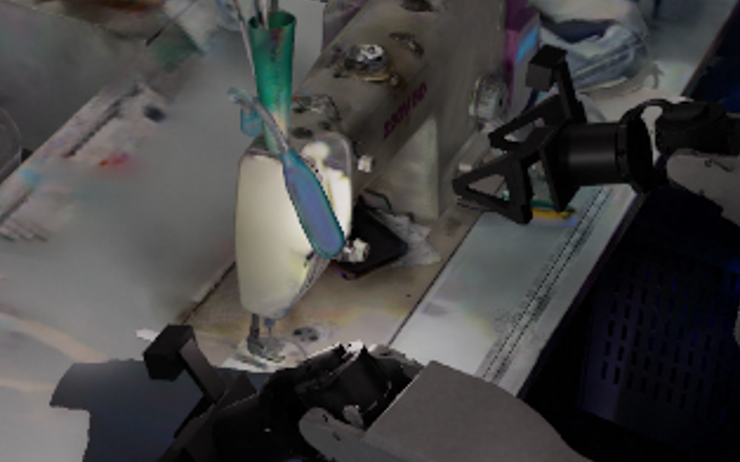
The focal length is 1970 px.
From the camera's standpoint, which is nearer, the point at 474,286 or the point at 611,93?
the point at 474,286

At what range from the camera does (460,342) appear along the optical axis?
1.802m

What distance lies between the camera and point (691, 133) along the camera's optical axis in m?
1.704

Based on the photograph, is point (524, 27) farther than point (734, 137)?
Yes

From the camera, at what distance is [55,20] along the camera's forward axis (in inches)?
88.28

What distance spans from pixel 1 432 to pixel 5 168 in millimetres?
432

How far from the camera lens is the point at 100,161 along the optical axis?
6.575 ft

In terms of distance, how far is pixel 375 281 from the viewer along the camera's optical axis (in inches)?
73.57

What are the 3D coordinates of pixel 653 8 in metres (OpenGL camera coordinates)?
(0.332, 0.261, -2.318)

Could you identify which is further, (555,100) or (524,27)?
(524,27)

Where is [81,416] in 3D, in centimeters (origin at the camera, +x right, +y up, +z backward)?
(-24.7, -15.8, -168.1)

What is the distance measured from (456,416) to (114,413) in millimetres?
393

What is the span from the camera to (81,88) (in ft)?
7.478

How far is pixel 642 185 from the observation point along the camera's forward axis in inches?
69.63

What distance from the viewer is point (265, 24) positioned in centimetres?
160.3

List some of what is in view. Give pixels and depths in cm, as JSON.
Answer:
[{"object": "dark blue crate", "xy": [724, 444], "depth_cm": 234.3}, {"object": "crumpled fabric", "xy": [585, 1], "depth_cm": 225.2}, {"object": "blue elongated paddle", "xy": [312, 218], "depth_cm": 156.1}]

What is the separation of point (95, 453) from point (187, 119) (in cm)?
53.9

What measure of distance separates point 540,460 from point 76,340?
21.34 inches
